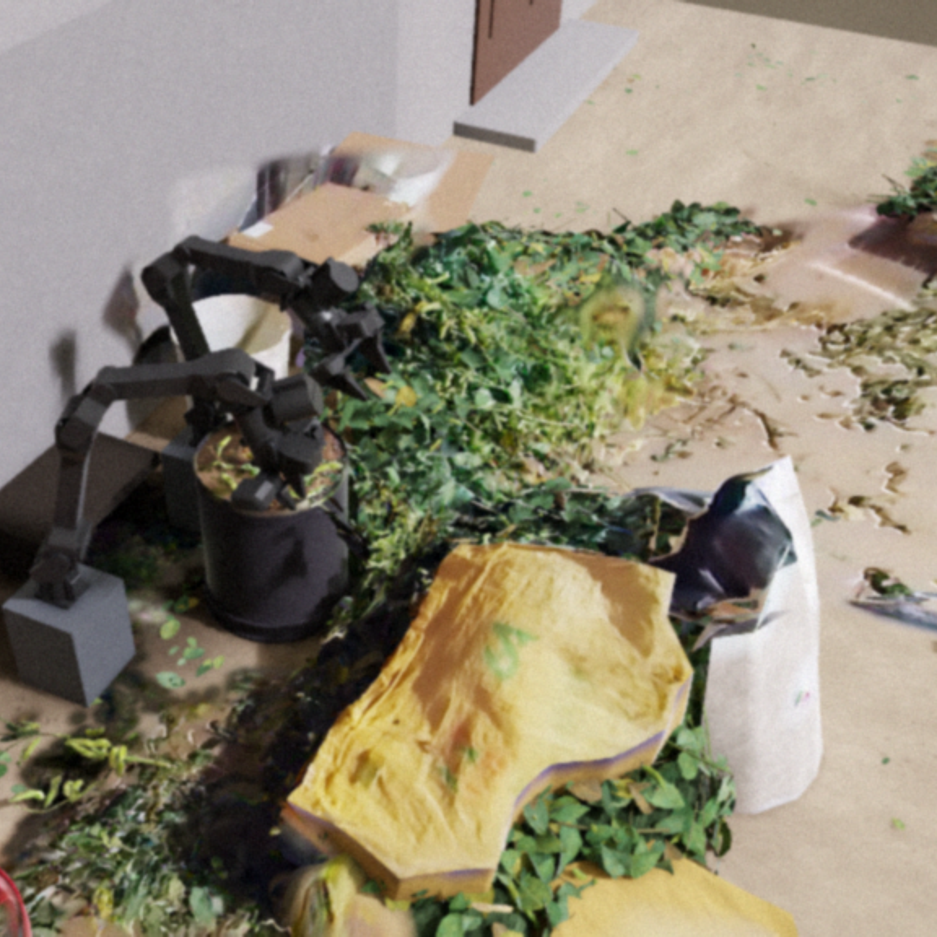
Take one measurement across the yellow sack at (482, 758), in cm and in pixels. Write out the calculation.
Real size: about 58.2 cm
Edge pixels: (388, 896), (619, 558)
Apparent size = sqrt((619 - 388)^2 + (896 - 558)^2) = 409 px
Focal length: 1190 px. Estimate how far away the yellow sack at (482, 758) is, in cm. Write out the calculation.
Depth = focal length * real size / apparent size = 1190 * 58.2 / 409 = 169.3 cm
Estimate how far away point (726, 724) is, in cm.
178.2
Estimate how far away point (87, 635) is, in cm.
196.1
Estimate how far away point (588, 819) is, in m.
1.708
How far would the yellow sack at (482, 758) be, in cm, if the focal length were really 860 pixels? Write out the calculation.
Depth = focal length * real size / apparent size = 860 * 58.2 / 409 = 122.4 cm
